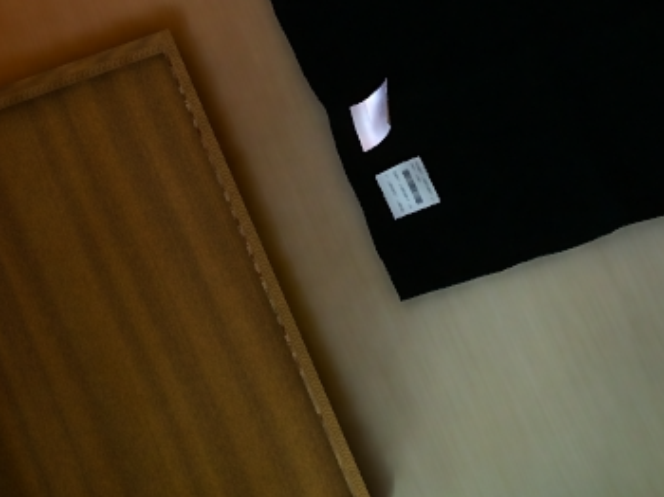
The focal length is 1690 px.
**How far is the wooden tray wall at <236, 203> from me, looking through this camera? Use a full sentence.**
The image puts the wooden tray wall at <236, 203> at a depth of 46.4 inches.

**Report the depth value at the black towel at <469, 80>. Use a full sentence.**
The black towel at <469, 80> sits 48.8 inches from the camera.

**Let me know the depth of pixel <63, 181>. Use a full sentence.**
The z-distance from the camera to pixel <63, 181> is 47.1 inches.

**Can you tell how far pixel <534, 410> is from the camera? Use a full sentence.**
The camera is separated from pixel <534, 410> by 45.9 inches.

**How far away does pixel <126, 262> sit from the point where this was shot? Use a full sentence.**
The range from the camera to pixel <126, 262> is 46.4 inches.

